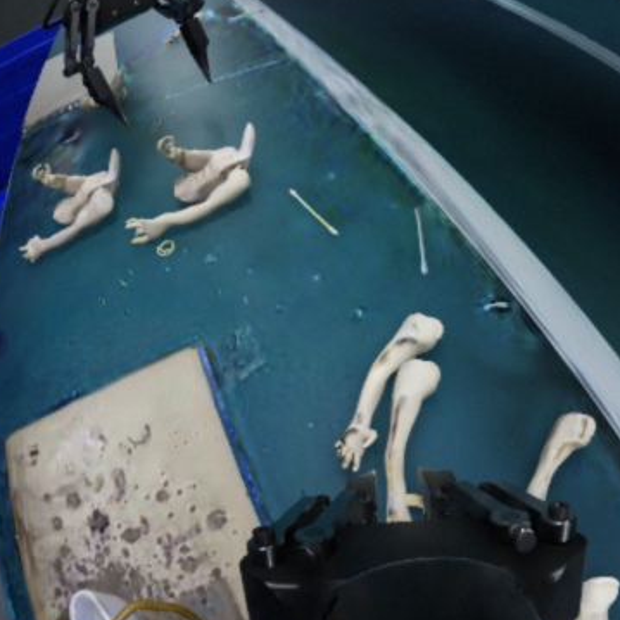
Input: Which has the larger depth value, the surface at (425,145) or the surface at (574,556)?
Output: That would be the surface at (425,145).
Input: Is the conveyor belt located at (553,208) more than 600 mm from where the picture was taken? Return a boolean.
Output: false
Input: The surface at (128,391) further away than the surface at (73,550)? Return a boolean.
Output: true
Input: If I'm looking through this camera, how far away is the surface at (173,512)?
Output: I'd say 238 mm.
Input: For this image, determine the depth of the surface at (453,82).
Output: Estimated at 504 mm.
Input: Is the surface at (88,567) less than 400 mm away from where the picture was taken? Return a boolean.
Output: true
